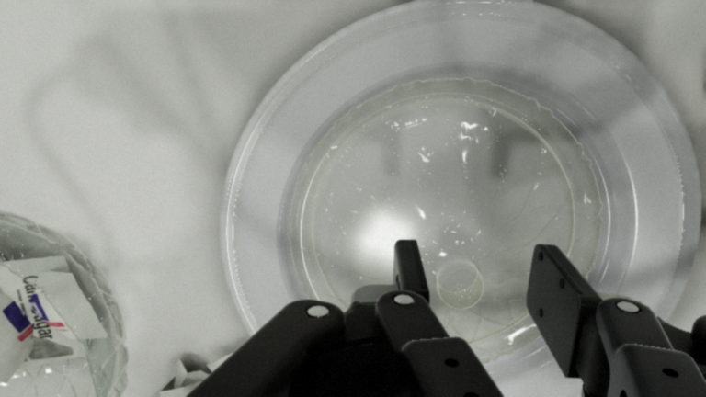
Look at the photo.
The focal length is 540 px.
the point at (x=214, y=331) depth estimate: 247 mm
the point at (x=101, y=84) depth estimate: 213 mm
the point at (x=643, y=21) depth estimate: 199 mm
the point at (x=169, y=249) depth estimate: 234 mm
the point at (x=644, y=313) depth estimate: 118 mm
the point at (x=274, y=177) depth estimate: 212 mm
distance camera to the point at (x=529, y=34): 191 mm
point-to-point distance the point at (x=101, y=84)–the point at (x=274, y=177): 77 mm
